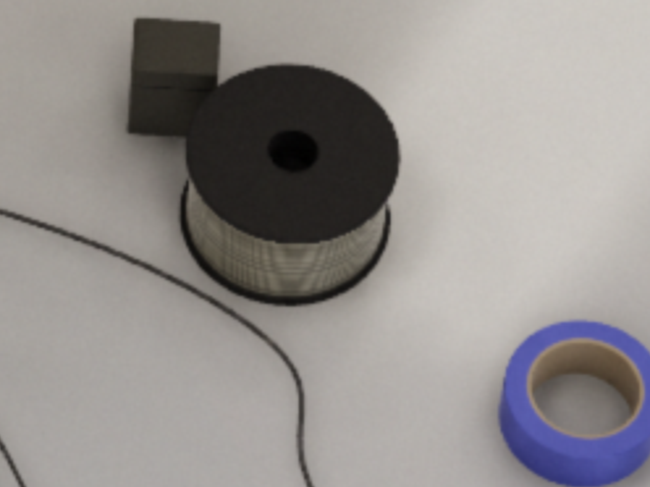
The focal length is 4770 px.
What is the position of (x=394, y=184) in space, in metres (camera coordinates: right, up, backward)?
(0.028, 0.024, -1.944)

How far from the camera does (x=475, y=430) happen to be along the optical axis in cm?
193.9

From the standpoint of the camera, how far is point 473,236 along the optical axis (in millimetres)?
1992

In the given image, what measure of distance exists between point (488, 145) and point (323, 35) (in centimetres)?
8.8

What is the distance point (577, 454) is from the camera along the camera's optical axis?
1.908 metres

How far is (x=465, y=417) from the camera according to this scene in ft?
6.373

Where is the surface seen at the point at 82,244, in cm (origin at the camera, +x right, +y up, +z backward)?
(-10.0, -0.1, -197.6)

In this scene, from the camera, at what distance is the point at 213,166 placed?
194.2cm

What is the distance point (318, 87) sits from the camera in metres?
1.967

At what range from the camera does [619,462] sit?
191.6 cm

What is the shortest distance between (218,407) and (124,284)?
7.0 cm

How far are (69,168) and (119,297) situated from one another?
0.219ft

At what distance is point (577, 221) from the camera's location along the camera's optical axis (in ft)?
6.564

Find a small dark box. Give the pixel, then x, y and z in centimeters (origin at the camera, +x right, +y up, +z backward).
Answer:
[171,72], at (-6.3, 7.1, -197.0)

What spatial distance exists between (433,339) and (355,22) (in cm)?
16.3
